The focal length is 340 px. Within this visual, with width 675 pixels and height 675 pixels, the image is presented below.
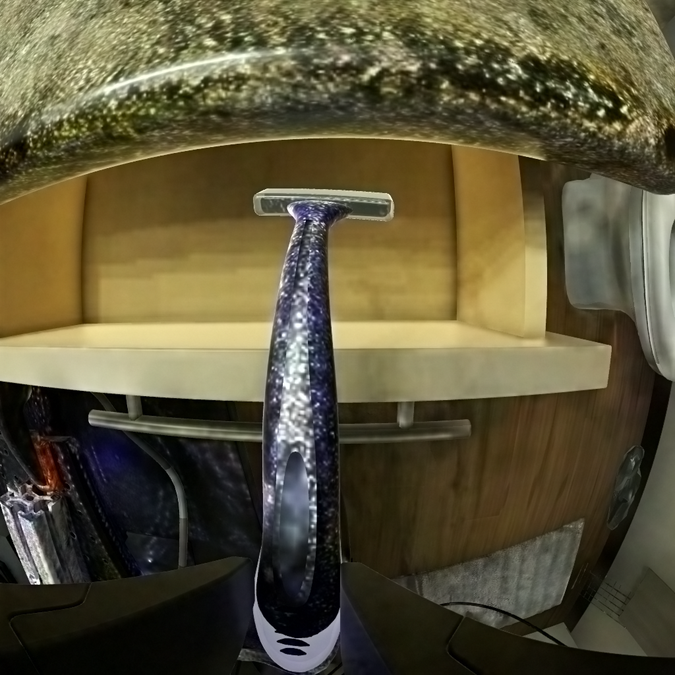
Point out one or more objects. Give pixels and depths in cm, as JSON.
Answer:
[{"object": "blue razor", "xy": [292, 449], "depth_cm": 5.7}]

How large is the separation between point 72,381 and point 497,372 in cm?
16.8

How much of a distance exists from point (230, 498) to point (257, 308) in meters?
0.126

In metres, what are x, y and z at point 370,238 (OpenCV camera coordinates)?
(0.021, -0.065, 0.217)

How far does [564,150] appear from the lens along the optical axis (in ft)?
0.244

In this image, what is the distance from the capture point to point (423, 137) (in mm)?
82

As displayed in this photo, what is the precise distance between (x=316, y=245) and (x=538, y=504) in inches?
53.28

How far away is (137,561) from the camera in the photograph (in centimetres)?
20.4

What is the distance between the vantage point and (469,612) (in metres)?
1.061

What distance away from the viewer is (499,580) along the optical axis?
1.040 meters

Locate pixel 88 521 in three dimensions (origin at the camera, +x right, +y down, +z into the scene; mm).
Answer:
(-193, 142, 188)

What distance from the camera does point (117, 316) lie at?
0.730 feet

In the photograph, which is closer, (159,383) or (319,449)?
(319,449)

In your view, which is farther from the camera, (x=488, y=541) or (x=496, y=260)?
(x=488, y=541)

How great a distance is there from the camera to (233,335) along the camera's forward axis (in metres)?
0.146

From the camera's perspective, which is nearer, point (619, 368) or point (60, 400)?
point (60, 400)

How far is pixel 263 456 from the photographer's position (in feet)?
0.197

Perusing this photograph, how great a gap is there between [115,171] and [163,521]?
10.56 inches
